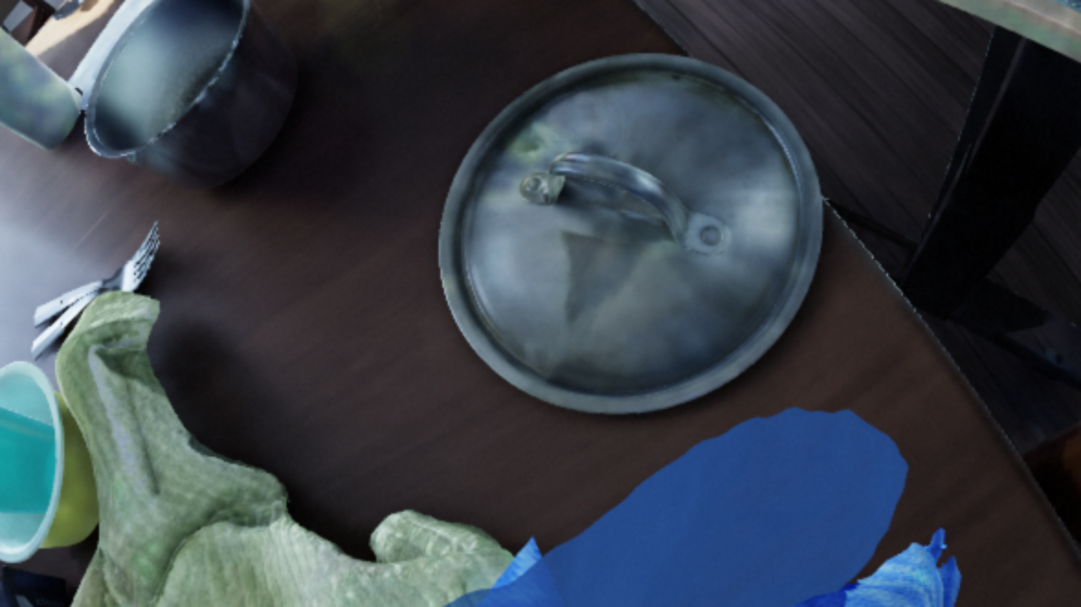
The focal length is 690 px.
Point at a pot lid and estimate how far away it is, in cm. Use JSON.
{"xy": [602, 169], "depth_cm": 28.6}
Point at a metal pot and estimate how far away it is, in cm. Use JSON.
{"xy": [213, 110], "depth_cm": 38.5}
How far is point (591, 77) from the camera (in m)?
0.369
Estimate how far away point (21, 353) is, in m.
0.478
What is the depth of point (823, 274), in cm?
28.5
